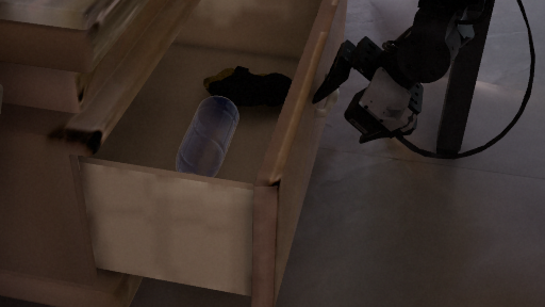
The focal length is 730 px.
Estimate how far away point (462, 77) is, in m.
1.224
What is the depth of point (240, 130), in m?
1.124
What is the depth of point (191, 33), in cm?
132.0
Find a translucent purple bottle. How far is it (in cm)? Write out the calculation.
Location: (212, 123)
Endpoints: (187, 128), (229, 145)
Size in the image = √((229 − 187)² + (145 − 128)²) = 45 px
Physical size ≈ 6.4 cm
Distance = focal length × physical size / size in the image = 730 × 6.4 / 45 = 103.8 cm
